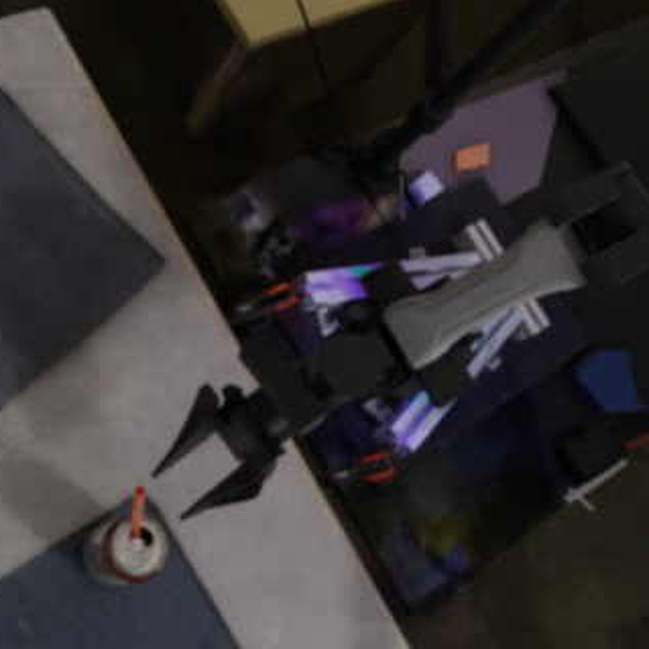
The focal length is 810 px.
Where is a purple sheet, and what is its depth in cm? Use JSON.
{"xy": [513, 163], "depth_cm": 131.9}
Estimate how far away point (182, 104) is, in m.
2.046
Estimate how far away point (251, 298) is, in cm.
107.5
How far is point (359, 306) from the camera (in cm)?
106.1
